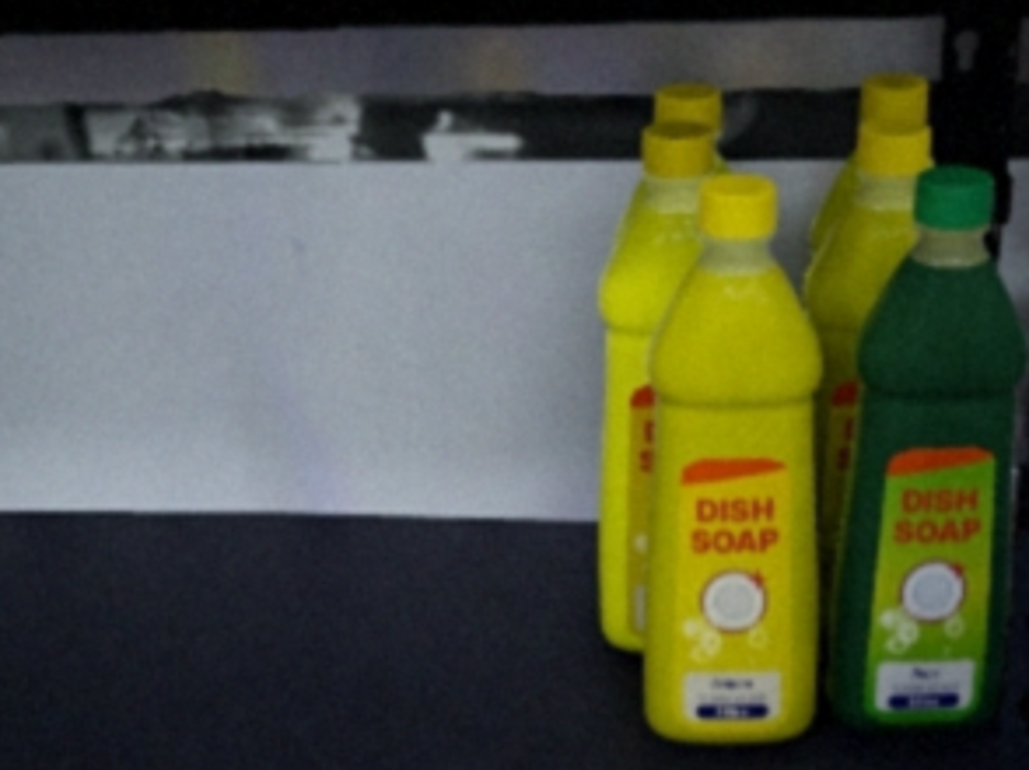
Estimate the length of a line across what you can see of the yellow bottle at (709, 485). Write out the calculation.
Actual span ≈ 7.4 cm
Edge pixels: (651, 485), (814, 487)
Apparent span = √((814 − 651)² + (487 − 485)²) = 163 px
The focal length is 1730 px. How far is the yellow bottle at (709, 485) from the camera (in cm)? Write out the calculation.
Depth = focal length × actual span ÷ apparent span = 1730 × 7.4 ÷ 163 = 78.5 cm
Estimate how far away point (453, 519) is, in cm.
105.2
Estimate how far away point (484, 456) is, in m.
1.04
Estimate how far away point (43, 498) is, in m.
1.07
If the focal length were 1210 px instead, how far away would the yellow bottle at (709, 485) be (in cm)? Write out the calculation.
Depth = focal length × actual span ÷ apparent span = 1210 × 7.4 ÷ 163 = 54.9 cm
